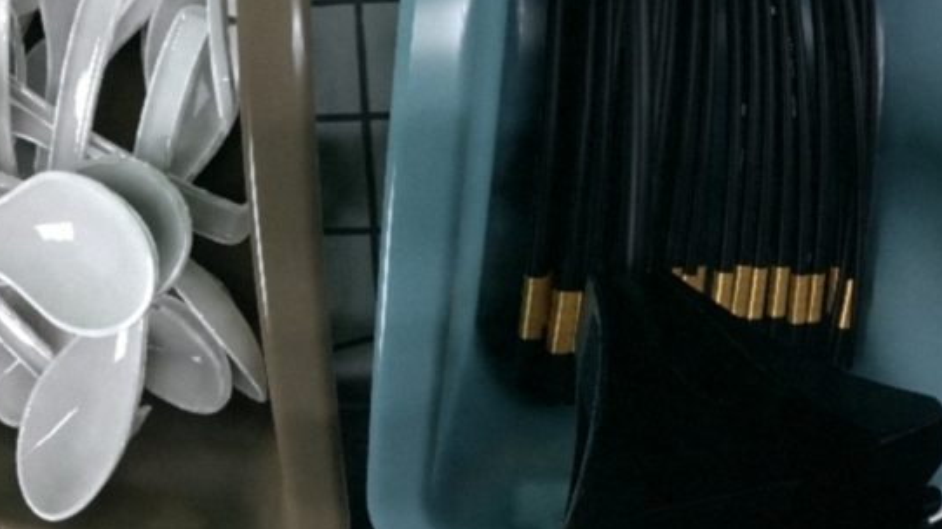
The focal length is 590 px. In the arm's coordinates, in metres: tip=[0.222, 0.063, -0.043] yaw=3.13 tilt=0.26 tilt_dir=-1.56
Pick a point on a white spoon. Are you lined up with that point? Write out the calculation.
White spoon: pixel (49, 246)
Going straight down, the gripper lands at: (567, 242)
Offset right in the picture ≈ -0.144 m
Offset up in the picture ≈ 0.008 m
Picture right, in the arm's axes = (cos(yaw), sin(yaw)) = (cos(3.13), sin(3.13)) = (-1.000, 0.012)
Picture up, in the arm's axes = (-sin(yaw), cos(yaw)) = (-0.012, -1.000)
Move = offset right × picture right + offset up × picture up = -0.144 × (-1.000, 0.012) + 0.008 × (-0.012, -1.000) = (0.144, -0.010) m
New position = tip + move = (0.222, 0.063) + (0.144, -0.010) = (0.366, 0.053) m
Length of the move = √(0.144² + (-0.010)²) = 0.144 m
Lined up (within 0.02 m)? 0.144 ≥ 0.02, so no
